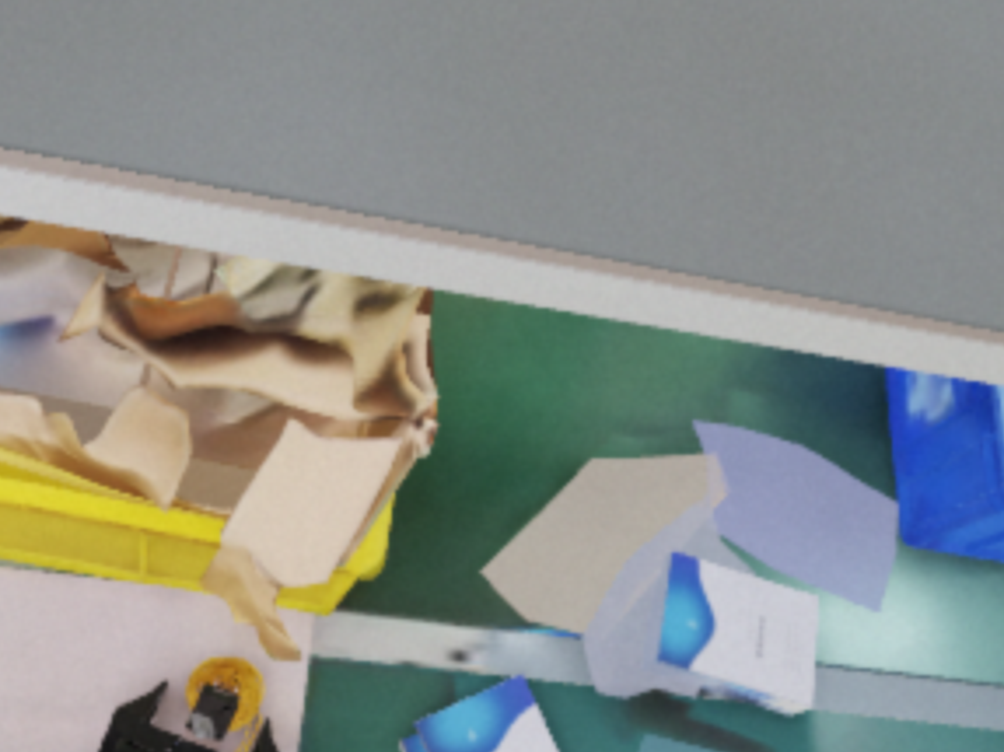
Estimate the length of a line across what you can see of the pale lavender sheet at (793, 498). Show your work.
Actual size ≈ 11.6 cm
Edges: (766, 564), (814, 451)
Size in pixels = √((814 − 766)² + (564 − 451)²) = 123 px
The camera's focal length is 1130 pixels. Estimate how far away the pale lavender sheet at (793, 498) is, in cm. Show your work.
Distance = focal length × actual size / size in pixels = 1130 × 11.6 / 123 = 106.6 cm
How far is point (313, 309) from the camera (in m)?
0.720
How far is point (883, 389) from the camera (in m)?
1.151
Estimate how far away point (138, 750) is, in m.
0.750
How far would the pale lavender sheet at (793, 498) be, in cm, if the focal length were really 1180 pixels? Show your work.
Distance = focal length × actual size / size in pixels = 1180 × 11.6 / 123 = 111.3 cm
